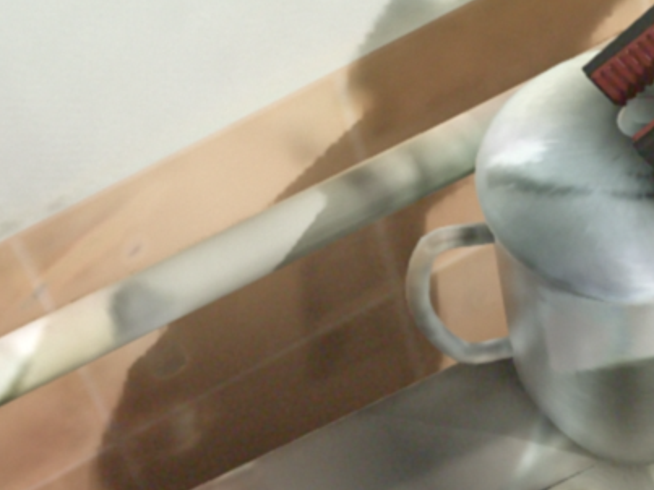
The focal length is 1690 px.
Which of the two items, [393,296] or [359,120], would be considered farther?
[393,296]

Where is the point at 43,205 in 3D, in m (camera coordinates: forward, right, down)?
(0.674, -0.113, -0.016)

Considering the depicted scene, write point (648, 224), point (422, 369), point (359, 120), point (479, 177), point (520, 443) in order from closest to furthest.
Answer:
1. point (648, 224)
2. point (479, 177)
3. point (520, 443)
4. point (359, 120)
5. point (422, 369)

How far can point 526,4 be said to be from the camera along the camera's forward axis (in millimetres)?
729

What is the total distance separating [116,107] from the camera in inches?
25.95

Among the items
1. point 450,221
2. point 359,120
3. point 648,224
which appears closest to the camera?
point 648,224

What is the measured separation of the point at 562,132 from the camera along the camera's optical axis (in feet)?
2.01

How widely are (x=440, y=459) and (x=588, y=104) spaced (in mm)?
152

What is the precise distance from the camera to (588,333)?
0.60m

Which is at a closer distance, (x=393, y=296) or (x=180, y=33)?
(x=180, y=33)

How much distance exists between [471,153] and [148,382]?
185mm

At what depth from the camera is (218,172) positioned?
0.71 m

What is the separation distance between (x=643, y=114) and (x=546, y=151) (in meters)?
0.04

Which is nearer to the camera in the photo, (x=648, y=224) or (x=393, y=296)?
(x=648, y=224)

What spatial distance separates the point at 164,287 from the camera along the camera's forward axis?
688 millimetres

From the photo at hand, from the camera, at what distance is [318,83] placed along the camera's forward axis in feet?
2.30

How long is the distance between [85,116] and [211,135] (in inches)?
2.37

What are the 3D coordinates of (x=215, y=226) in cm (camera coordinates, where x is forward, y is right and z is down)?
(72.8, -4.8, -0.8)

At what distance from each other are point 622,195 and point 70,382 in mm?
281

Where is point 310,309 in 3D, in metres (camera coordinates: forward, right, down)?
(0.793, -0.008, 0.030)

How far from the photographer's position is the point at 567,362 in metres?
0.62

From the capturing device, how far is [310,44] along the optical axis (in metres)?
0.69

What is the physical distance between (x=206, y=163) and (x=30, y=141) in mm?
82
